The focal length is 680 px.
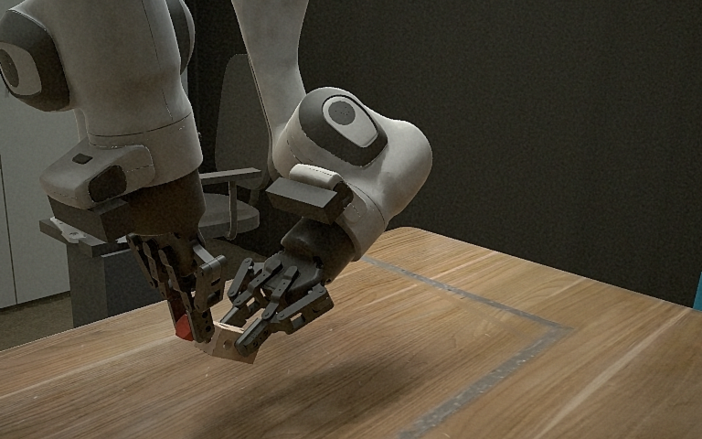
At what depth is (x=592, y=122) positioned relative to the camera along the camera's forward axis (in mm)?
2266

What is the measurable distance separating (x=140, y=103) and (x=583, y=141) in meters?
2.01

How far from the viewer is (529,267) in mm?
1203

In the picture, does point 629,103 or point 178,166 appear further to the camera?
point 629,103

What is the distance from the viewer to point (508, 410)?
76.0 centimetres

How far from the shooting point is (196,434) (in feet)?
2.28

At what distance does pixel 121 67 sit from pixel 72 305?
919 millimetres

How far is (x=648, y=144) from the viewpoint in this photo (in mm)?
2172

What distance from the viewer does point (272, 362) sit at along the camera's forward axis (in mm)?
845

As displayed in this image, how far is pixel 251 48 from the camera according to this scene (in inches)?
35.34

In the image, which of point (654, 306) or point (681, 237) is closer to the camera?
point (654, 306)

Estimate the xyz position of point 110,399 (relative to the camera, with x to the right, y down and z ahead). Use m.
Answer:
(-0.267, 0.199, 0.754)

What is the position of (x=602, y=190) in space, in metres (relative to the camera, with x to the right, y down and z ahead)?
(0.853, -0.098, 2.305)

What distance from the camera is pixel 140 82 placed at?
1.723 ft

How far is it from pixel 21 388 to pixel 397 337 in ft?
1.51

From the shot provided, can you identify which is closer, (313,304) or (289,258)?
(313,304)

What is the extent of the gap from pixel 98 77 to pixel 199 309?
8.74 inches
